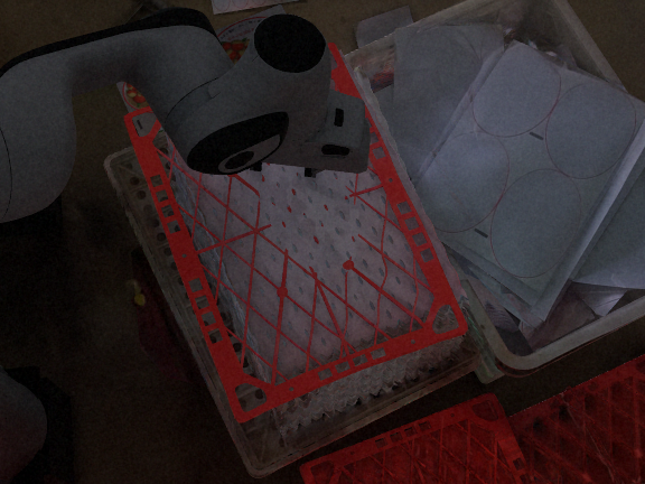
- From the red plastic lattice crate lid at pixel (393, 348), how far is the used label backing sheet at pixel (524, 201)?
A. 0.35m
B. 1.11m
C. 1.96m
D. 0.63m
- A
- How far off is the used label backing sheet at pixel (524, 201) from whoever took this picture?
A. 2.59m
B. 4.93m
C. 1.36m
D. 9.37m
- C
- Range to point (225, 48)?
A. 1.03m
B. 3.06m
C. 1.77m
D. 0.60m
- C
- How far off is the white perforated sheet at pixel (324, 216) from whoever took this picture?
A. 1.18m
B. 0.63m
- A
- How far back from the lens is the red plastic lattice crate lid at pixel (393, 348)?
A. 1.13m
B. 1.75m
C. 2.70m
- A
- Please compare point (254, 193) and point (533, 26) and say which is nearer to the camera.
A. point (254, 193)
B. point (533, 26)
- A
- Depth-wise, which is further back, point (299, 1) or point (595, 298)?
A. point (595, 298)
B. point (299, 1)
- B
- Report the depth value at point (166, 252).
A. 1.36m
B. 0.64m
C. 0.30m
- A
